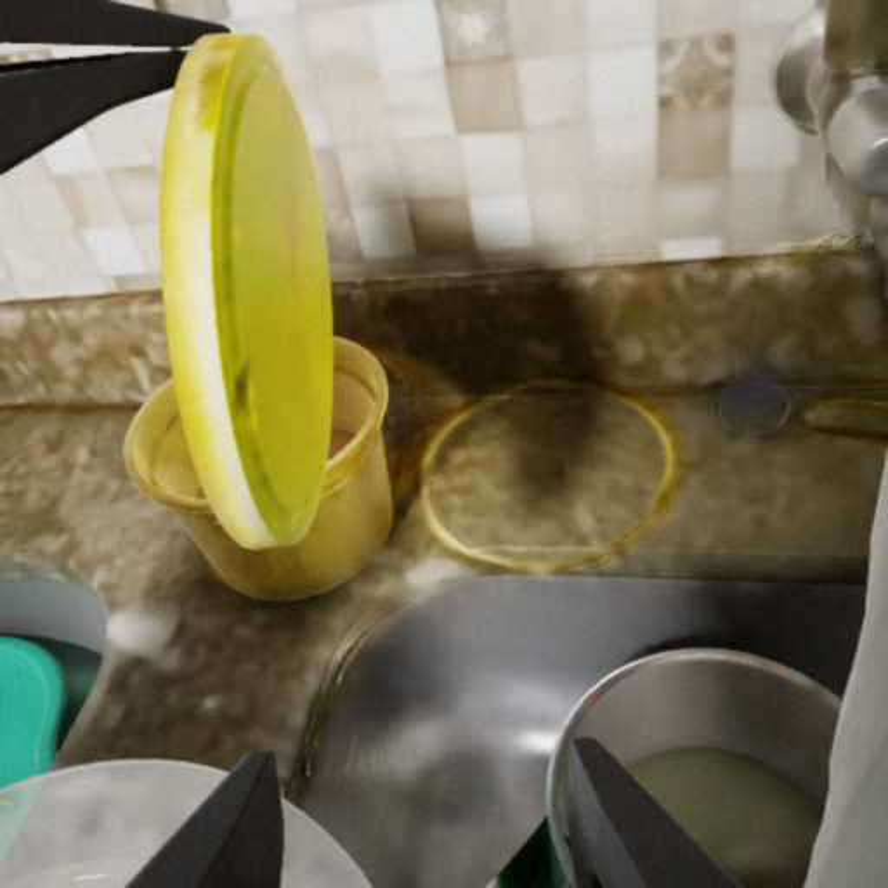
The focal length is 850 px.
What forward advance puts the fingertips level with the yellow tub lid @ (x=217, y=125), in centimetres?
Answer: About 8.3 cm, forward only.
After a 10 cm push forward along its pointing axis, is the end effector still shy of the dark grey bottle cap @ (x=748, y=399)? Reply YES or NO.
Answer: YES
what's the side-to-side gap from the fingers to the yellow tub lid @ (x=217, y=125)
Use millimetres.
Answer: I'd say 35 mm to the left.
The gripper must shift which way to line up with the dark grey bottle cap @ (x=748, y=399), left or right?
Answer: Right, no doubt.
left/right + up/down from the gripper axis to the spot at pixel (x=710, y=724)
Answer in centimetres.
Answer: The alignment correction needed for the spot at pixel (x=710, y=724) in the gripper's own frame is 12.8 cm to the right and 18.4 cm down.
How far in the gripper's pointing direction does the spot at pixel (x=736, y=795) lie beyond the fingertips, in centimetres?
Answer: 19.6 cm or so.
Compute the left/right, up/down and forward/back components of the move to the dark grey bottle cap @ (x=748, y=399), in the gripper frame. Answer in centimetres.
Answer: It's 15.8 cm to the right, 6.2 cm down and 29.8 cm forward in the gripper's frame.
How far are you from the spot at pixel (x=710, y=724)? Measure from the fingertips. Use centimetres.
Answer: I estimate 31.0 cm.
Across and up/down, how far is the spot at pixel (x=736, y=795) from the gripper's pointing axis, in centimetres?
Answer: In the gripper's own frame, pointing the fingers straight at the spot at pixel (x=736, y=795) calls for a shift of 13.7 cm to the right and 20.8 cm down.
